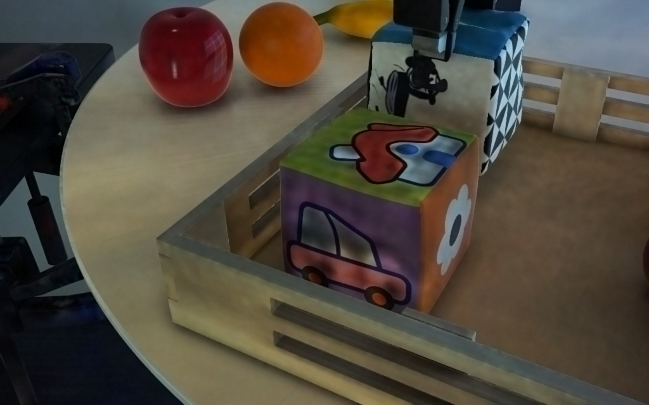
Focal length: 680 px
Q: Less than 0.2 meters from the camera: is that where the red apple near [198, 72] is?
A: No.
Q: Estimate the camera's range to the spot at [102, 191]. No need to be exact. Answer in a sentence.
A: The camera is 0.46 meters from the spot at [102, 191].
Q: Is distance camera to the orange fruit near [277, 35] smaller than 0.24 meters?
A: No.
